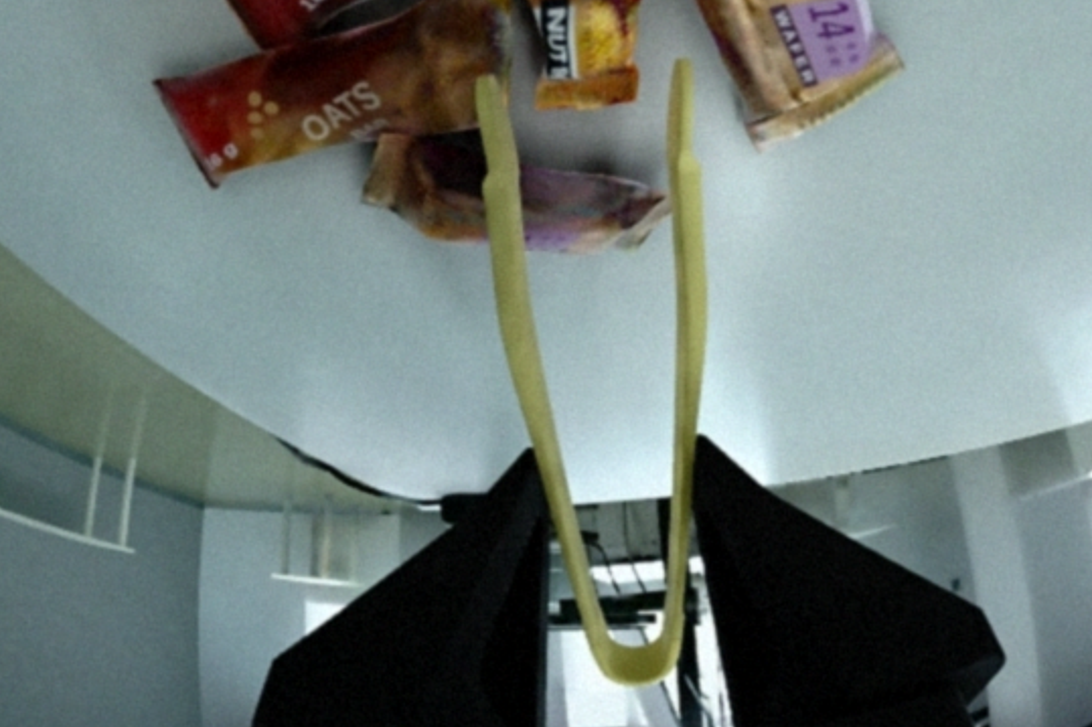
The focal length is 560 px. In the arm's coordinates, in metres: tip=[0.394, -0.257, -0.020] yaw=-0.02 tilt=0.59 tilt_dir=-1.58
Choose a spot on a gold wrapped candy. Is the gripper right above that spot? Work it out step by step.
Gold wrapped candy: pixel (574, 35)
Where the gripper would land: (599, 235)
Gap right in the image ≈ -0.001 m
Gap up in the image ≈ 0.060 m
Image right, in the arm's axes = (cos(yaw), sin(yaw)) = (cos(-0.02), sin(-0.02)) = (1.000, -0.020)
Image up, in the arm's axes = (-sin(yaw), cos(yaw)) = (0.020, 1.000)
Move = gap right * image right + gap up * image up = -0.001 * (1.000, -0.020) + 0.060 * (0.020, 1.000) = (0.000, 0.060) m
Goal = tip + move = (0.394, -0.257) + (0.000, 0.060) = (0.394, -0.197) m
Distance to move = sqrt(0.000^2 + 0.060^2) = 0.060 m
Lined up (within 0.02 m)? 0.060 >= 0.02, so no
